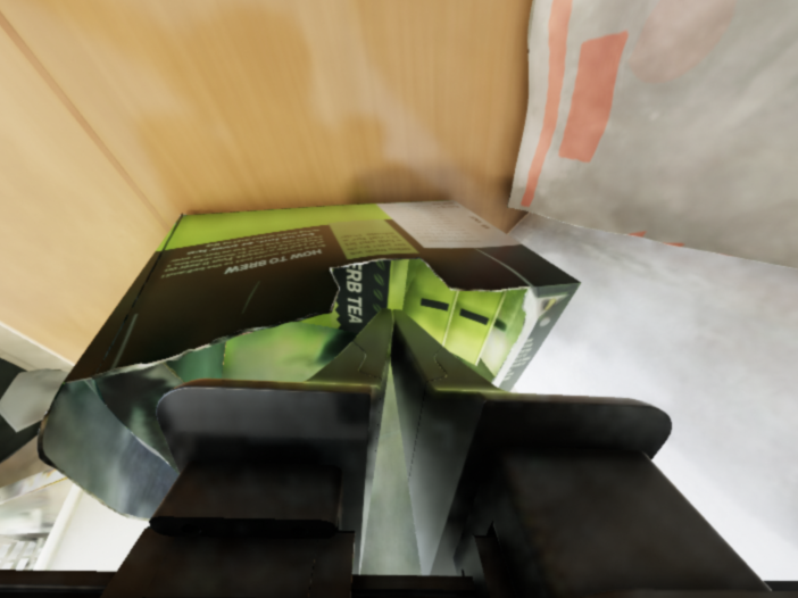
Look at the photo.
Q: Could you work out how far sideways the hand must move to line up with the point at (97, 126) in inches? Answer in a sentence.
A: The side-to-side move that centers the gripper on the point at (97, 126) is 3.8 inches to the left.
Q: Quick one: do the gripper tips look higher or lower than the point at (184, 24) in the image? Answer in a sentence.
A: In the image, the gripper tips appear lower than the point at (184, 24).
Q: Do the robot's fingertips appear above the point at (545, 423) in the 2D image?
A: Yes.
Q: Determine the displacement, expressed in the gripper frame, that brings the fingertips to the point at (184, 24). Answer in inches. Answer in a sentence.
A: It's 2.5 inches to the left, 3.8 inches up and 0.5 inches forward.
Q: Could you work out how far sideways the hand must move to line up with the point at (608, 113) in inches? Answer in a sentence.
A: The side-to-side move that centers the gripper on the point at (608, 113) is 3.1 inches to the right.
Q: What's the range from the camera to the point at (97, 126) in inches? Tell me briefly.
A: The scene depth at the point at (97, 126) is 3.4 inches.
